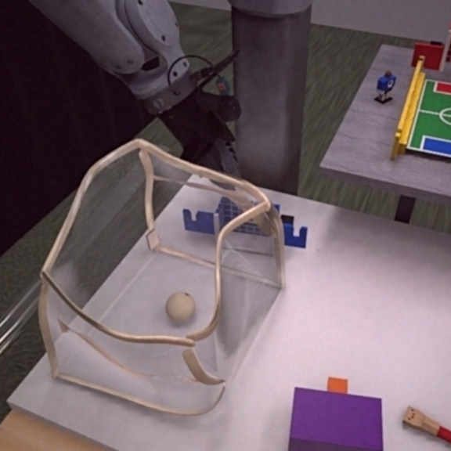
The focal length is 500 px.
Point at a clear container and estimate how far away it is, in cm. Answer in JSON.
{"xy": [127, 190], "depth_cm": 65.1}
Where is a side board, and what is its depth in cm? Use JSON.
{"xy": [411, 106], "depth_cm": 77.0}
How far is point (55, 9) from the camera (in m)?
0.522
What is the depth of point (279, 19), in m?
0.731
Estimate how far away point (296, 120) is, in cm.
90.5
